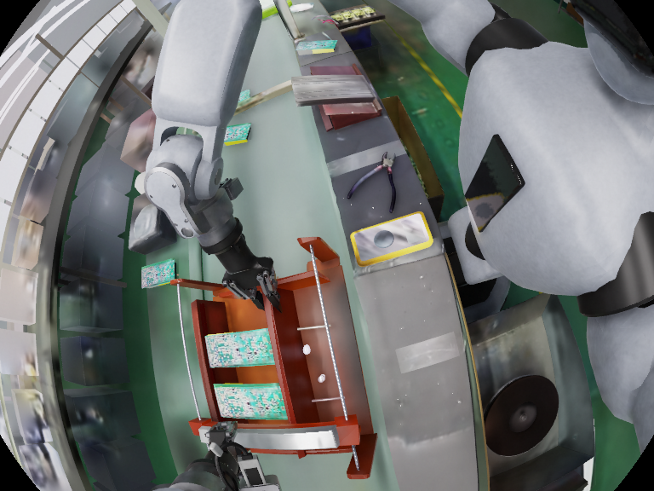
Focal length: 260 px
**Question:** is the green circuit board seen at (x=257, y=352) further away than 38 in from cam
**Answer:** no

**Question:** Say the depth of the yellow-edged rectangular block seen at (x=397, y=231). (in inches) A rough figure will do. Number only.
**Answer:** 22

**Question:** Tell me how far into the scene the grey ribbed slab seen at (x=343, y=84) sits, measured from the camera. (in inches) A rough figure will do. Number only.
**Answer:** 27

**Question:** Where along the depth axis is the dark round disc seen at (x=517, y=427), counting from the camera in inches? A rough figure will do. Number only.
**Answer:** 19

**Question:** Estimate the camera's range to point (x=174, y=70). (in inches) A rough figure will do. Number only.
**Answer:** 8

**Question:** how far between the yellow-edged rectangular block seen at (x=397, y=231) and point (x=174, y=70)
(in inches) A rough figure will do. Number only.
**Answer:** 20

